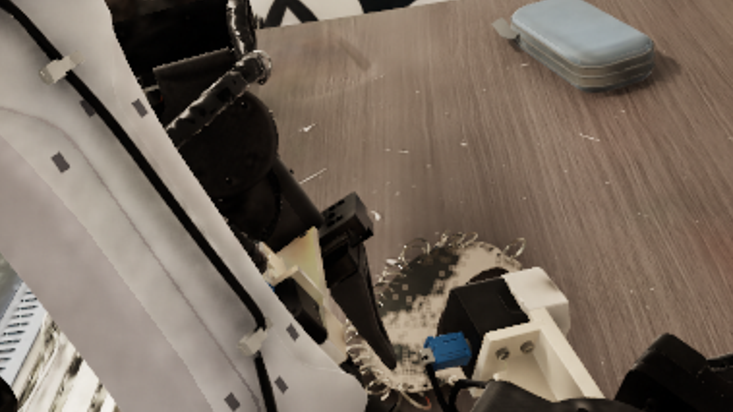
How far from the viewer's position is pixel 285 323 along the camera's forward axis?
31.1 centimetres

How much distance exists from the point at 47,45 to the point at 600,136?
685 mm

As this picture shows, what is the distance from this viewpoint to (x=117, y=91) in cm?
28.6

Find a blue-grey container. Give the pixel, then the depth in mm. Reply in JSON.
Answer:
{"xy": [569, 24], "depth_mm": 1010}

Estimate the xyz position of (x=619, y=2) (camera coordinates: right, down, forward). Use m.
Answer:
(0.300, -0.240, 1.143)

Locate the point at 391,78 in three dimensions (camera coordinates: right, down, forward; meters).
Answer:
(0.028, -0.142, 1.078)

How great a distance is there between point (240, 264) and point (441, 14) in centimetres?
96.3

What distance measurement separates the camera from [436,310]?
2.263 feet

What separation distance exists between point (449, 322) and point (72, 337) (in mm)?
171

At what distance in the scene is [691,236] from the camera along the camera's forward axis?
72.5 cm

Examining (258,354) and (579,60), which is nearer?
(258,354)

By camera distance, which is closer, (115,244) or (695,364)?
(115,244)

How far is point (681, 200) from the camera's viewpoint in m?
0.769

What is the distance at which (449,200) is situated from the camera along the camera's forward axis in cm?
83.4

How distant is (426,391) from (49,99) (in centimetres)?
41.5

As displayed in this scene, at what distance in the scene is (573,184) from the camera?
0.819m

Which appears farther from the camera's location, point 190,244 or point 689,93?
point 689,93

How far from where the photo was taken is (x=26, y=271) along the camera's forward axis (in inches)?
11.63
